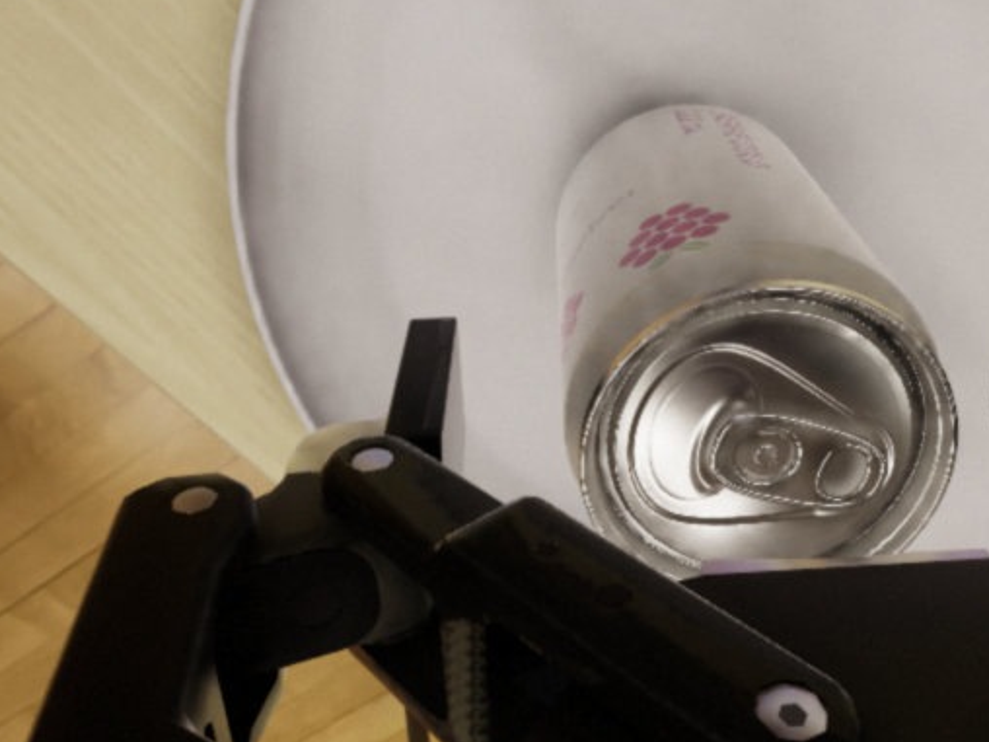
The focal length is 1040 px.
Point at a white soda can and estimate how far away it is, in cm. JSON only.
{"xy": [729, 293], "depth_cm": 13.6}
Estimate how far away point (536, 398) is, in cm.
26.3
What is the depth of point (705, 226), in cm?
15.4
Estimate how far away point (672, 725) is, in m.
0.079
